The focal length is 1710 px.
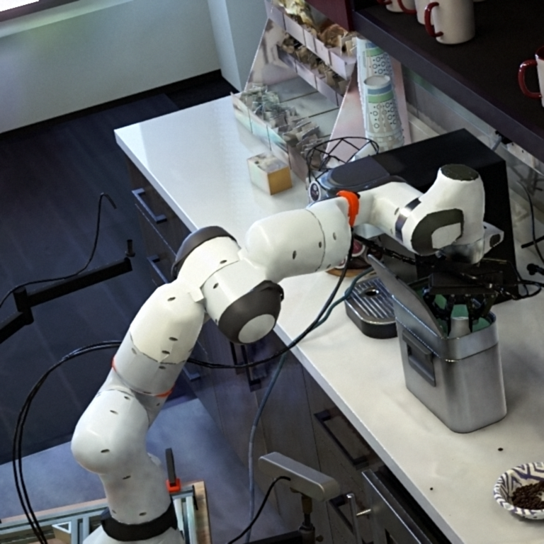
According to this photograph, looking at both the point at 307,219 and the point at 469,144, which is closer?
the point at 307,219

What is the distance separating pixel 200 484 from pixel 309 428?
0.45 meters

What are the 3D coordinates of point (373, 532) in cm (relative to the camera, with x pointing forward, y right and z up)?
(335.5, 19.9, -50.9)

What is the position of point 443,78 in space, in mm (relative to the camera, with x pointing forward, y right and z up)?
(3147, 314, 355)

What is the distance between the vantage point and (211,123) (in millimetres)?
4749

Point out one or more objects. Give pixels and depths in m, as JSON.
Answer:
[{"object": "patterned paper bowl", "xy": [501, 494], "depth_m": 3.027}, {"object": "silver bin", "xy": [435, 372], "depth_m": 3.246}, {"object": "coffee pod carousel", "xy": [314, 191], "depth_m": 3.793}, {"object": "mug", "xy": [454, 18], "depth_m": 3.212}]

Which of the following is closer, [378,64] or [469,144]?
[469,144]

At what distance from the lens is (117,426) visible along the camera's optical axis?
9.490ft

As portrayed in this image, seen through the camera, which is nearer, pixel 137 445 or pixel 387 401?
pixel 137 445

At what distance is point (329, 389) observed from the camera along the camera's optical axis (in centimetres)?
350.1

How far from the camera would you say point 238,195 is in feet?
14.19

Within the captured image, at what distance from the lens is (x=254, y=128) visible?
4607 millimetres

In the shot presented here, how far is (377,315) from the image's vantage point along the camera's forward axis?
3.62 m

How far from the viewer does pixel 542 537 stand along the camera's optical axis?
295.5cm

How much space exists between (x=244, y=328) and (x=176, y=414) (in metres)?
2.33

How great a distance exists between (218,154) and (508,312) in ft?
3.96

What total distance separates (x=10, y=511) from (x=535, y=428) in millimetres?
2000

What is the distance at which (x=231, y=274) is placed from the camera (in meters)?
2.80
